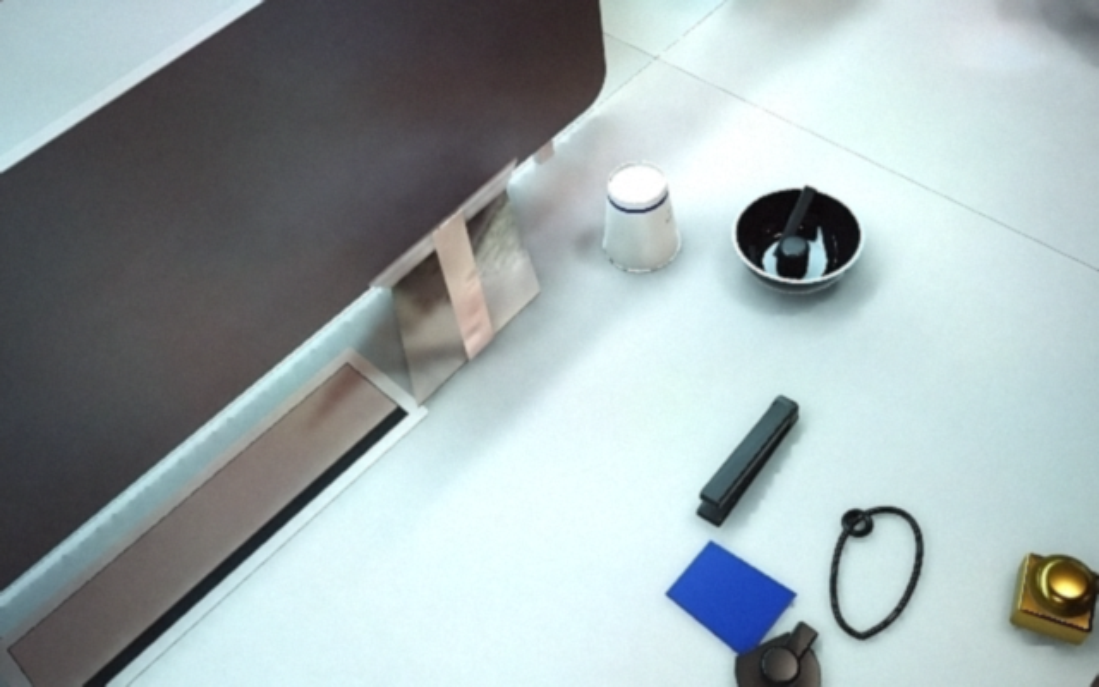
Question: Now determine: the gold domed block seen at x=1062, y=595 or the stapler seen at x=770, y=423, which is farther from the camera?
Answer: The stapler.

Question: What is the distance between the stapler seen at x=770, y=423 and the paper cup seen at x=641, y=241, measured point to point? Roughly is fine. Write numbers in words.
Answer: Nine inches.

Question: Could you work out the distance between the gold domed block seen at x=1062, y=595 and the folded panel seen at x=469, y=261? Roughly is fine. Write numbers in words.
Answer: Twenty inches.

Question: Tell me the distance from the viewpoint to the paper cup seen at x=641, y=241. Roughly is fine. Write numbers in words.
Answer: Thirty-eight inches.

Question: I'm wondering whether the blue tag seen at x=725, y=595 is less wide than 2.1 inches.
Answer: No.

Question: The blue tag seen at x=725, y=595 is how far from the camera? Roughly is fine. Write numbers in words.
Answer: Thirty-one inches.

